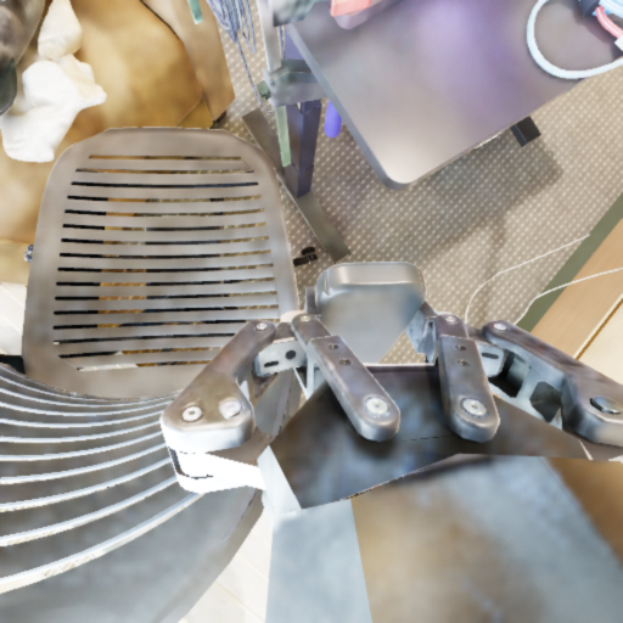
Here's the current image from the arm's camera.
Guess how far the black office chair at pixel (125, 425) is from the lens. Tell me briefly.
Around 0.280 m.
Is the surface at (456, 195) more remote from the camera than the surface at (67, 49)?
Yes.
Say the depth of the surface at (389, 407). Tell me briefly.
Roughly 0.072 m.
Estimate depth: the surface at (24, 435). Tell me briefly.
0.271 m or so.
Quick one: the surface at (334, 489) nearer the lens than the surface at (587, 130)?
Yes.
